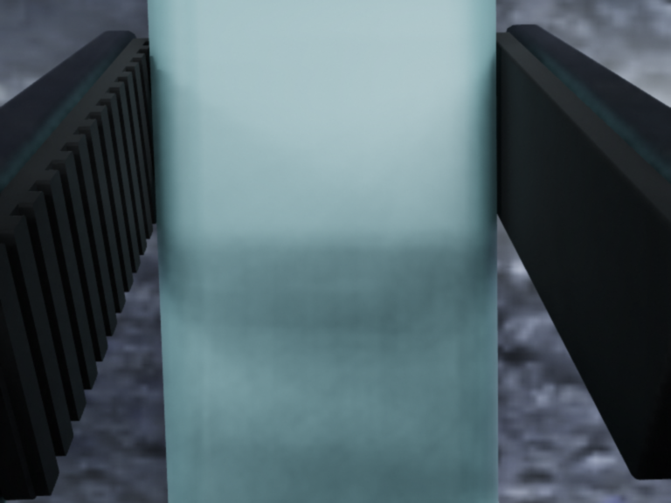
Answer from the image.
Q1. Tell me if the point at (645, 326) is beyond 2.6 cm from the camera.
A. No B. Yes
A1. B.

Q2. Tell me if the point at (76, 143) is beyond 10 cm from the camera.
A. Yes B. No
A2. B.

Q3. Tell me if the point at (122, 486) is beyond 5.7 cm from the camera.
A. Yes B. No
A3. A.

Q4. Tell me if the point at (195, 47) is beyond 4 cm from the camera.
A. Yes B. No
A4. A.

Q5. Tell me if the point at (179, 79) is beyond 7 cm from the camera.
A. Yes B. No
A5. A.

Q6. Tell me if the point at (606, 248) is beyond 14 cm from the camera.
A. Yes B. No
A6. B.

